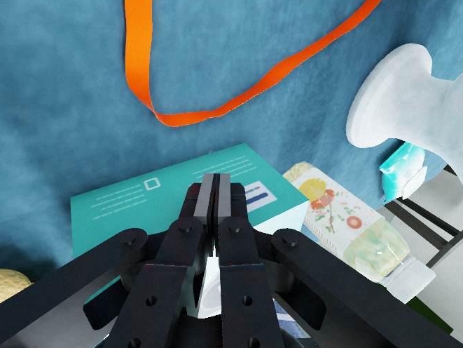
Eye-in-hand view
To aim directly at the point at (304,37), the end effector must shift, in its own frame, up.
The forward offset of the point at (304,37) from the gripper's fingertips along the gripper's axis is 142 mm.
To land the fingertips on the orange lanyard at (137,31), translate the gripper 49 mm to the left, 75 mm up and 65 mm forward.
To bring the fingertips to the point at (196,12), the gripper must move 16 mm to the left, 87 mm up and 88 mm forward.
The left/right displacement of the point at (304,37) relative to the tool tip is 72 mm to the right.
